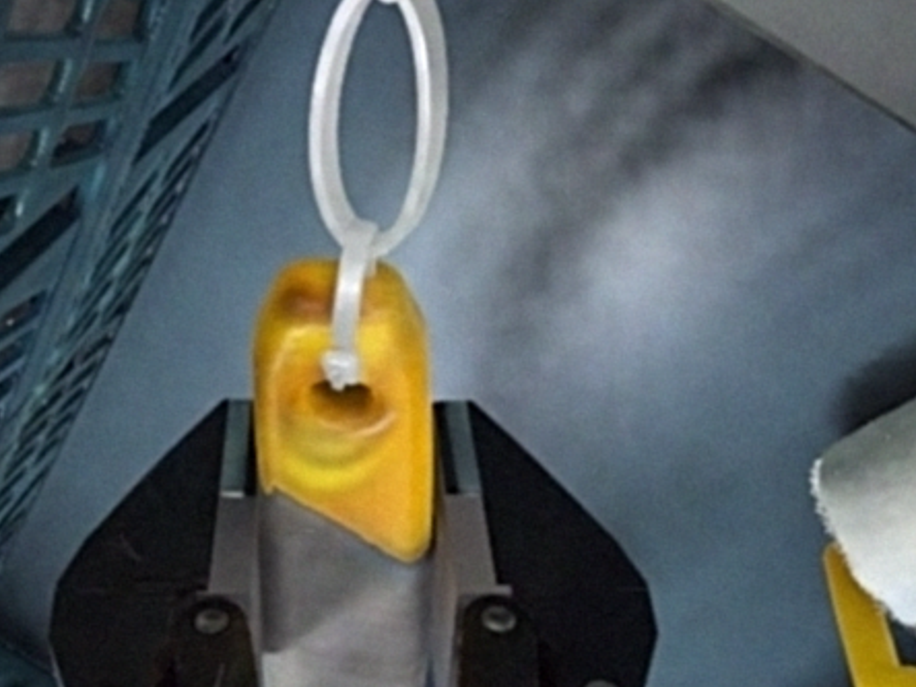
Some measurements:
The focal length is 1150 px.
From the fingertips, how far forward (along the gripper axis) is the paint roller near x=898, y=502, in cm?
1.6
Check whether the end effector's approach axis comes within 4 cm of the paint roller. (yes/no)
No.
